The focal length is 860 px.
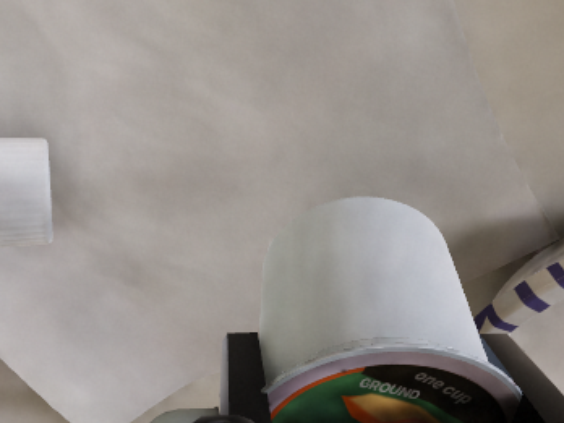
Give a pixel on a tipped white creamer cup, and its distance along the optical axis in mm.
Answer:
(12, 193), 217 mm

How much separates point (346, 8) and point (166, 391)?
160 mm

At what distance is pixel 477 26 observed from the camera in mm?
232

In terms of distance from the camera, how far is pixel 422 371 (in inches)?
5.32

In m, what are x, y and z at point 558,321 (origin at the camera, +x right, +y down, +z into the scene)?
(0.095, 0.039, 0.308)

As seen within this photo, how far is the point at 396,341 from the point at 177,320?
6.59 inches

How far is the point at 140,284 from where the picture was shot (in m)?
0.281

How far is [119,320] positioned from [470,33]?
14.4 centimetres

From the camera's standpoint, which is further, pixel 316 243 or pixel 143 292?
pixel 143 292

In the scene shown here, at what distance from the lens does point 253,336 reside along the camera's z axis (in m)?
0.158

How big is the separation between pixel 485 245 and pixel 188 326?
10.2cm

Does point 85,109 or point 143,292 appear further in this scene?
point 143,292

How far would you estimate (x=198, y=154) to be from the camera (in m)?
0.250

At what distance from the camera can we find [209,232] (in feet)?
0.885

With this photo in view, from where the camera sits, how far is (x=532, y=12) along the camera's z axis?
231 mm

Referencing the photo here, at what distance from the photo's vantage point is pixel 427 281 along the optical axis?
0.499ft

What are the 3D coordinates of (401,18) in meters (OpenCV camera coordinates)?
(0.030, -0.049, 0.227)

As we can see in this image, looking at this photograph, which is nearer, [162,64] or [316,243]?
[316,243]
